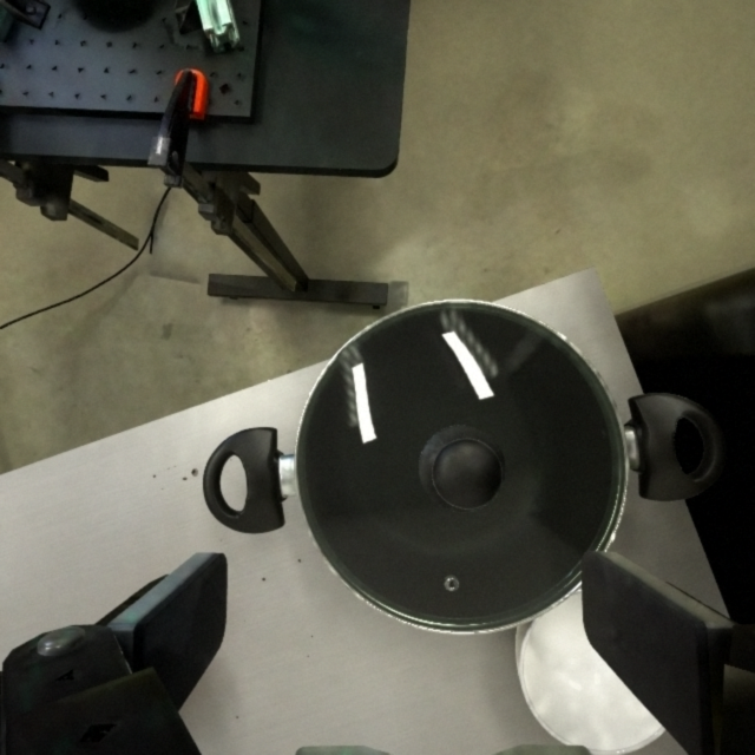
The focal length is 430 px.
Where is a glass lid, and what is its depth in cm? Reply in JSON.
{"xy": [453, 490], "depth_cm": 26.9}
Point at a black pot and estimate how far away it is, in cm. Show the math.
Pixel: (656, 413)
Opposite edges: (670, 394), (682, 500)
Apparent size = sqrt((682 - 670)^2 + (500 - 394)^2) = 107 px
Real size ≈ 7.9 cm
Distance from the camera = focal length * real size / apparent size = 430 * 7.9 / 107 = 31.7 cm
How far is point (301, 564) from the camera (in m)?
0.43
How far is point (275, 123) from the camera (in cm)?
40.1
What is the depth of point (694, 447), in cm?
49.2
